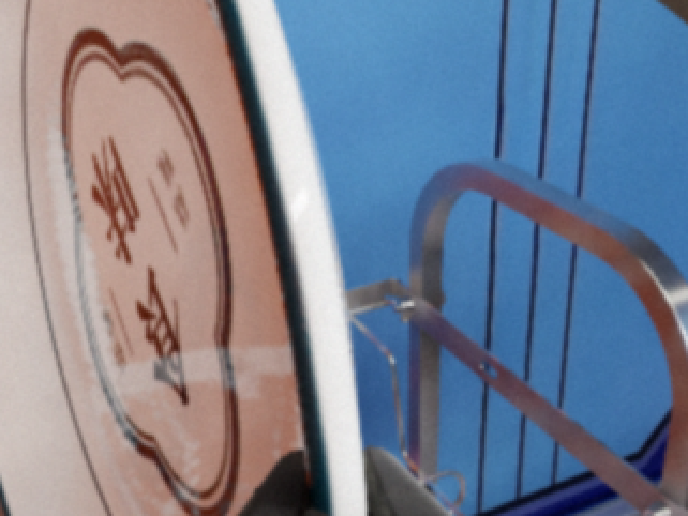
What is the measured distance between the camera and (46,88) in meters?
0.21

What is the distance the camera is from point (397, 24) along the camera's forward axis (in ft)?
1.95

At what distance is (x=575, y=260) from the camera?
0.74 m

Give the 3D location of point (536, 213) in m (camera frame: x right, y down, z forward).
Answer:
(0.069, -0.016, 0.370)

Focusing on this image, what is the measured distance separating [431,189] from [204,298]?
286 millimetres

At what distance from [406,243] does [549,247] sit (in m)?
0.12

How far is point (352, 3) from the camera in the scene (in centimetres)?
57.3

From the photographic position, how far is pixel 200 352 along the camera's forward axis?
0.518 feet

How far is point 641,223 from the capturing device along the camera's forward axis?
761 millimetres

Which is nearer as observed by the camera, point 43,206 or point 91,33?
point 91,33

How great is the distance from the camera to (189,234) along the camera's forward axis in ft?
0.50

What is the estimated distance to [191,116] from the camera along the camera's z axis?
0.468 ft

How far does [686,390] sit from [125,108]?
0.22m

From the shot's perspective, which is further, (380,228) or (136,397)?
(380,228)

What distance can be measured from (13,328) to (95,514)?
0.05m

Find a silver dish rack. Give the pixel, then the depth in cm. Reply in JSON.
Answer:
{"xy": [665, 294], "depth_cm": 32.3}

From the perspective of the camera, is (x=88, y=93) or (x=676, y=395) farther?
(x=676, y=395)

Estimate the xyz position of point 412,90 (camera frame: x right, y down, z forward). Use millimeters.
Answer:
(41, -101, 617)
